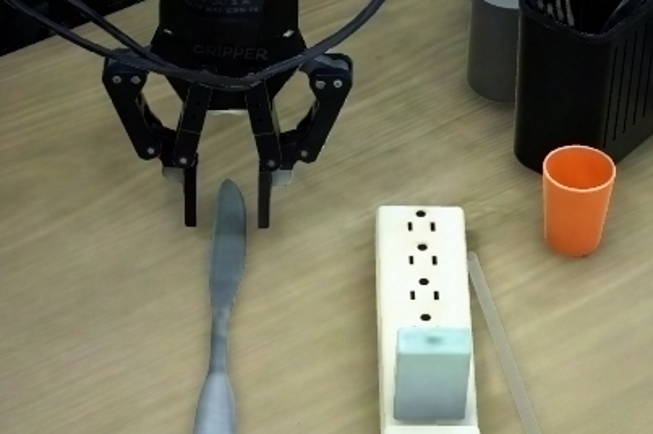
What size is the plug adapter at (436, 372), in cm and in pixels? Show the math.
True size ~ 3.9 cm
Edges: (393, 371), (469, 374)
Apparent size = sqrt((469 - 393)**2 + (374 - 371)**2) = 76 px
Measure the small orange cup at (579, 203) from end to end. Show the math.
True size ~ 6.2 cm
Edges: (579, 145), (579, 255)
Apparent size = 255 - 145 = 110 px
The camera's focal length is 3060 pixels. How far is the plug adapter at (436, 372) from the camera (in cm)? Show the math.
Distance from the camera = focal length * true size / apparent size = 3060 * 3.9 / 76 = 157.0 cm
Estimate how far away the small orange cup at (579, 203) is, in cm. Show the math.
Distance from the camera = focal length * true size / apparent size = 3060 * 6.2 / 110 = 172.5 cm
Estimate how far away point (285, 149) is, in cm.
168.2
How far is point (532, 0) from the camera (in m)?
1.699
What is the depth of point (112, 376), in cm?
163.0
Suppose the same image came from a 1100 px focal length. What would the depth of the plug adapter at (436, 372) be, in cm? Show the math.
Distance from the camera = focal length * true size / apparent size = 1100 * 3.9 / 76 = 56.4 cm
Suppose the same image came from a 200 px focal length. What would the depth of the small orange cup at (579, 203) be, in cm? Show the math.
Distance from the camera = focal length * true size / apparent size = 200 * 6.2 / 110 = 11.3 cm
